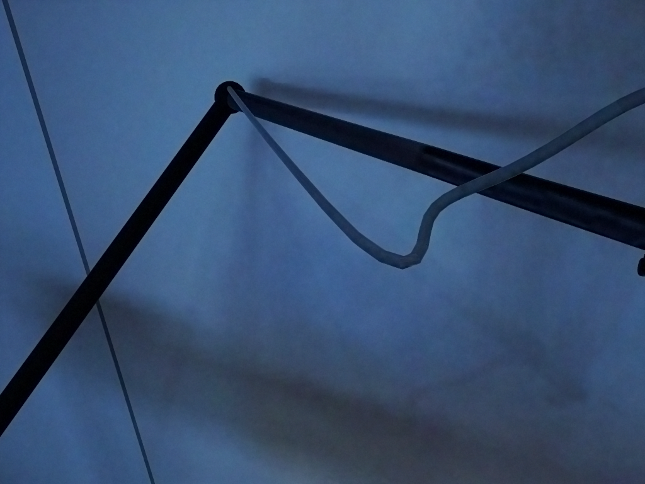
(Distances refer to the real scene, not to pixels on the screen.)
### How far would I have to move to get from pixel (516,191) to pixel (89,299) in a straight line? No need to be exact.
~43 cm

### Distance between pixel (244,101) and pixel (576,202) please
No need to be exact.
~40 cm

### Camera distance of pixel (446,162)? No need to be exact.
~44 cm

### between pixel (244,101) and pixel (610,118) which is further from camera
pixel (244,101)

### What distance separates pixel (576,202) from the camera? No need to be exact.
~36 cm

### which is nearer, pixel (516,191) or pixel (89,299)
pixel (516,191)

### Could you tell me how far apart pixel (446,162) and pixel (180,178) really are? No need to be exact.
~33 cm

